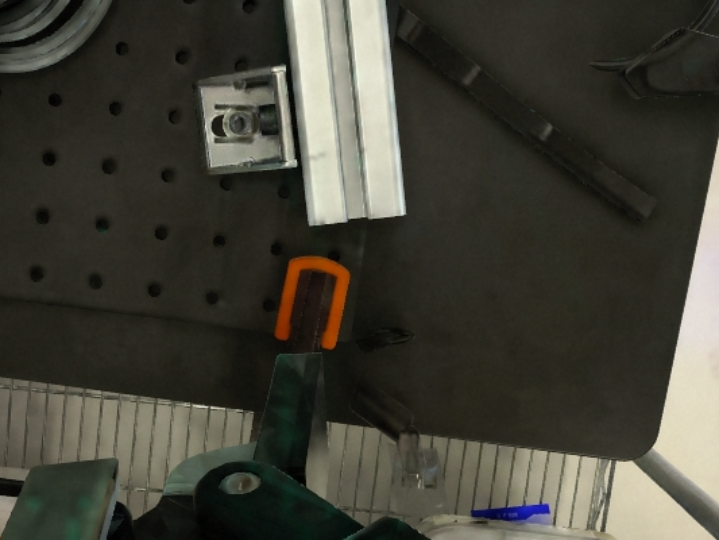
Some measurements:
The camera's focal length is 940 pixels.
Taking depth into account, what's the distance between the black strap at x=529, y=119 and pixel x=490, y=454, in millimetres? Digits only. 874
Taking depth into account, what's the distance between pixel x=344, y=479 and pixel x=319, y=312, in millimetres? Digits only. 864
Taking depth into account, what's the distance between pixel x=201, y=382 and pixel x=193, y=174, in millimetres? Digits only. 96
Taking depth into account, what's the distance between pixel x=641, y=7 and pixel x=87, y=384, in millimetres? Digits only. 305
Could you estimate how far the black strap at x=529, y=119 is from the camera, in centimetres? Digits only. 42.5
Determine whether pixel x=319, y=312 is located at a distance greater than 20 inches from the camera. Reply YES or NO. NO
